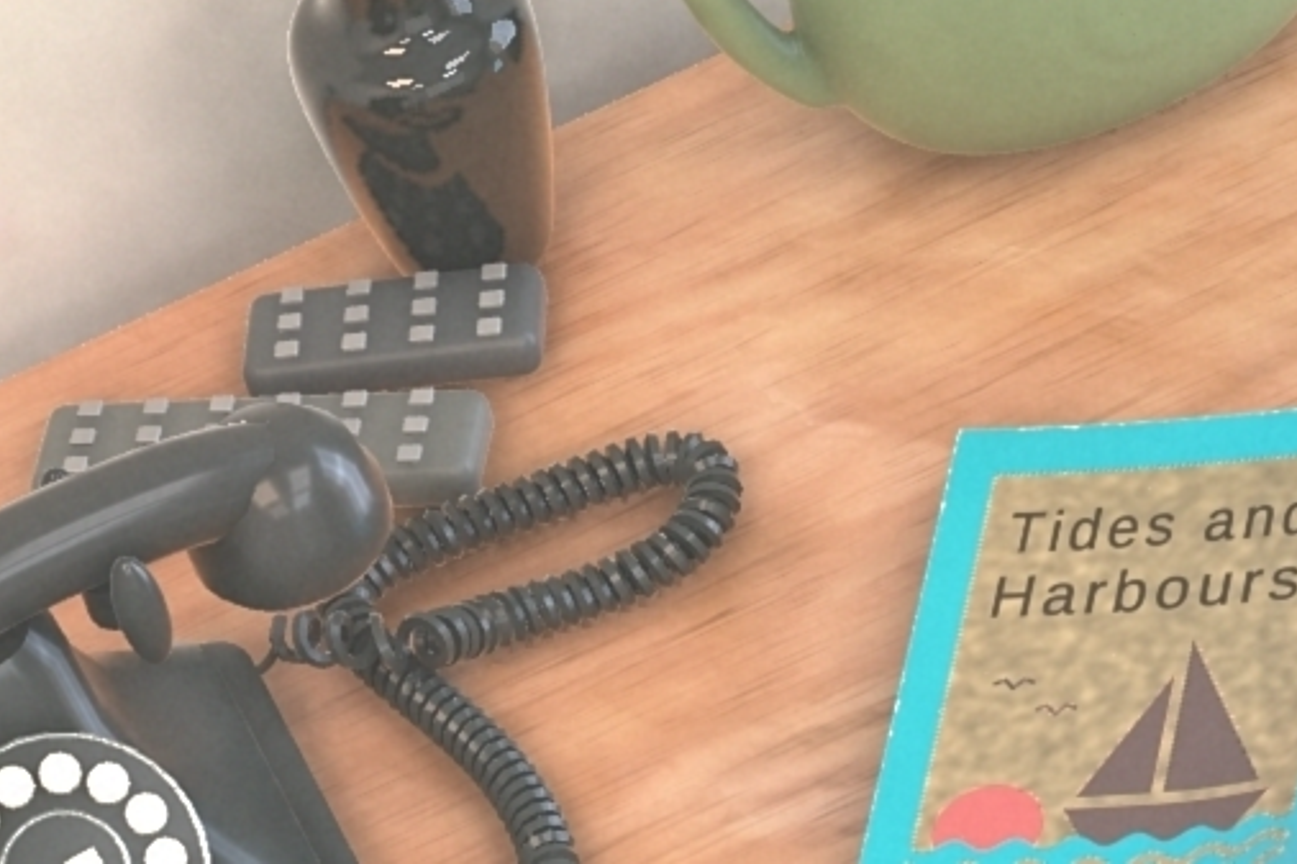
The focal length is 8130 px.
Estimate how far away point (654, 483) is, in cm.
229.3
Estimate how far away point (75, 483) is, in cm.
215.4
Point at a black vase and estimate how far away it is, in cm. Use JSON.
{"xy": [452, 119], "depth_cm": 231.3}
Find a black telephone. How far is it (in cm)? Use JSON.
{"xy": [244, 498], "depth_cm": 216.2}
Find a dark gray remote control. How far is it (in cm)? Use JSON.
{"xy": [326, 339], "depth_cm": 235.3}
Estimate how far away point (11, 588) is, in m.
2.141
